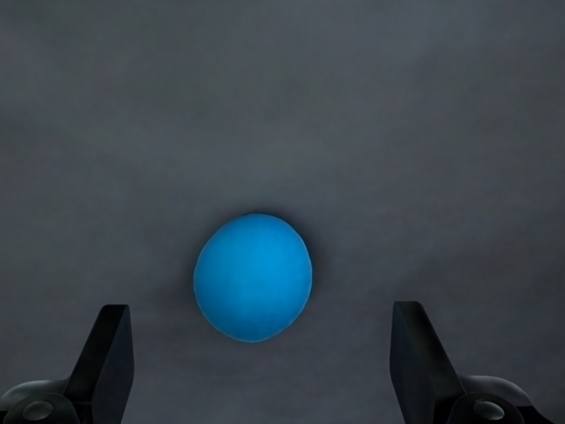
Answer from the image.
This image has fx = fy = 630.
distance camera to the blue ball at (264, 270):
0.159 m.
point (140, 281) depth (from camera):
0.191 m.
real distance the blue ball at (264, 270) to point (248, 298):
0.009 m.
